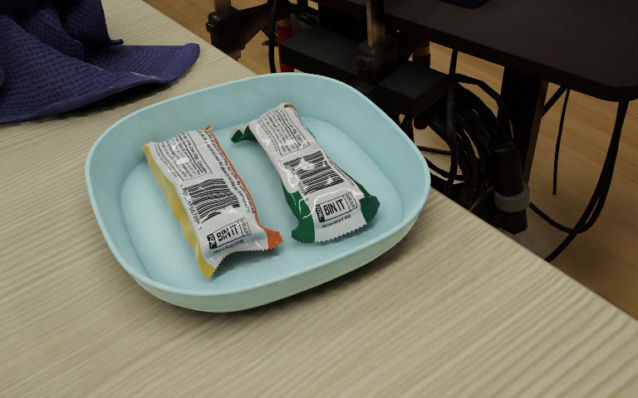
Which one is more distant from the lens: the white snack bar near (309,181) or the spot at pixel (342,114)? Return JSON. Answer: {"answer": "spot at pixel (342,114)"}
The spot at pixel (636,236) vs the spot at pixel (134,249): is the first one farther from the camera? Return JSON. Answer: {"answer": true}
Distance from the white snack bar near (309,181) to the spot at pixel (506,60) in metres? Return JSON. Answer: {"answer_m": 0.208}
